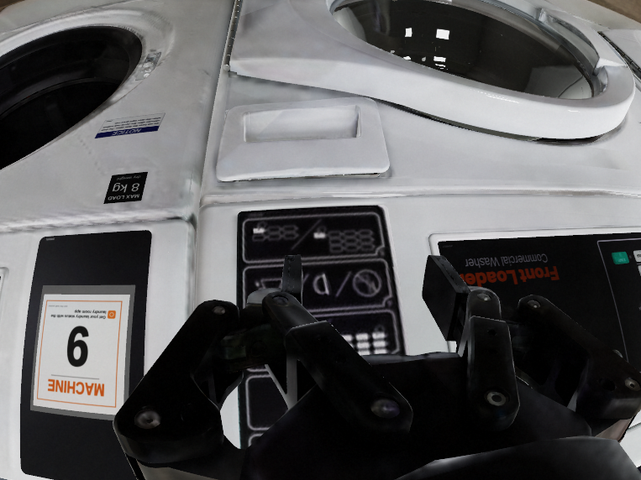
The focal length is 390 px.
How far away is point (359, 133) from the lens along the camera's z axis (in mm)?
327

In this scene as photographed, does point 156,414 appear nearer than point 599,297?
Yes

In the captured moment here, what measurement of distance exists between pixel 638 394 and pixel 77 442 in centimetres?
30.7

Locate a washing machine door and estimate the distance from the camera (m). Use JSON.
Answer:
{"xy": [530, 66], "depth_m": 0.578}

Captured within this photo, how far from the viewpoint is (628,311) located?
26.4 centimetres

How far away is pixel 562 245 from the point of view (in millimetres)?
287

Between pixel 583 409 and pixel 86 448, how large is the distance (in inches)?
11.20

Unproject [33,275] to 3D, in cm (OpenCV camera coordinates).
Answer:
(-23.4, 2.8, 25.9)

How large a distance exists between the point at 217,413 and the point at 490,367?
0.063 meters

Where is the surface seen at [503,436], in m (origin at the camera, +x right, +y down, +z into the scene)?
(0.040, 0.042, 0.071)

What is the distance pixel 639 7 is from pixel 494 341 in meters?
1.601

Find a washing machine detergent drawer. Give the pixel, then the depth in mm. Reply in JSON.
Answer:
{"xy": [313, 135], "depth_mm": 349}

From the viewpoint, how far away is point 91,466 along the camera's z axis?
0.206 meters

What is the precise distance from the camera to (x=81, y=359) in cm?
23.7

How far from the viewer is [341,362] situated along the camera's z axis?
0.086 m

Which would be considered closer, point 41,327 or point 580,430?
point 580,430

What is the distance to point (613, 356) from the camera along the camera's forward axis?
0.301 ft

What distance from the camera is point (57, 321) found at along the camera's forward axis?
24.6cm

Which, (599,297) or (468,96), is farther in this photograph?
(468,96)
